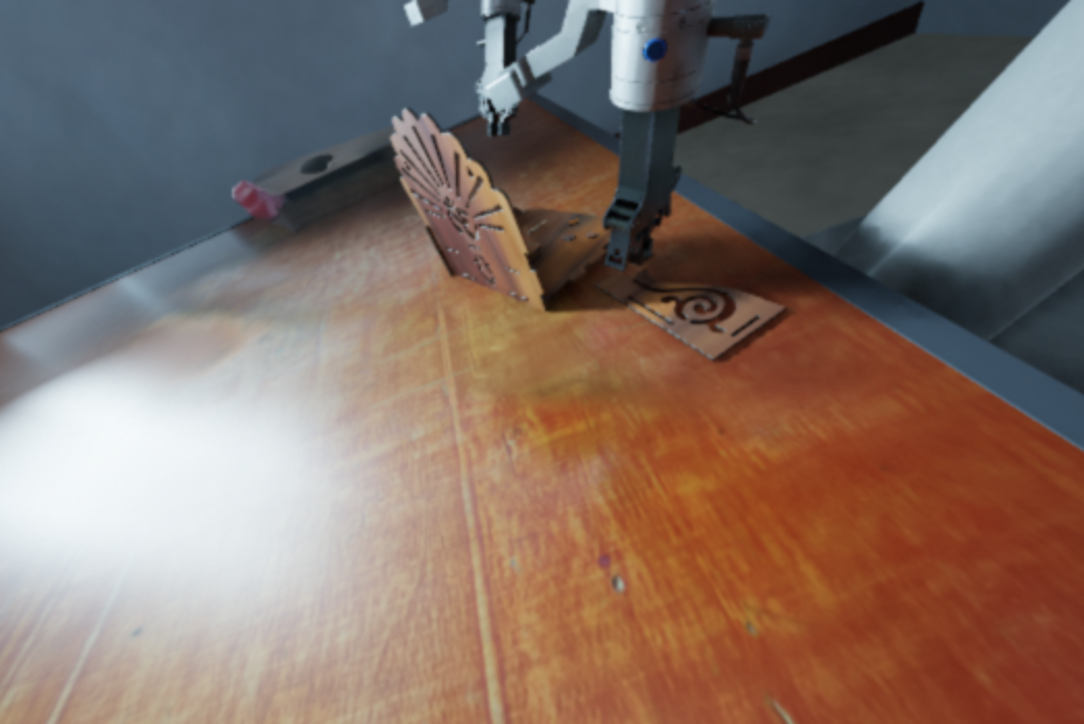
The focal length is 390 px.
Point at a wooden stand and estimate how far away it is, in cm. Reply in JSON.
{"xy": [496, 237], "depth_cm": 40.7}
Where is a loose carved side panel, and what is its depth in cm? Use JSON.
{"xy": [749, 305], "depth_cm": 35.2}
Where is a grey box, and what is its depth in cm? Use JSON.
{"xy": [347, 179], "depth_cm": 92.9}
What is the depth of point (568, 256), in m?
0.483
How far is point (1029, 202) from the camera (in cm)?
35.9
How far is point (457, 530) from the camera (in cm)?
29.9
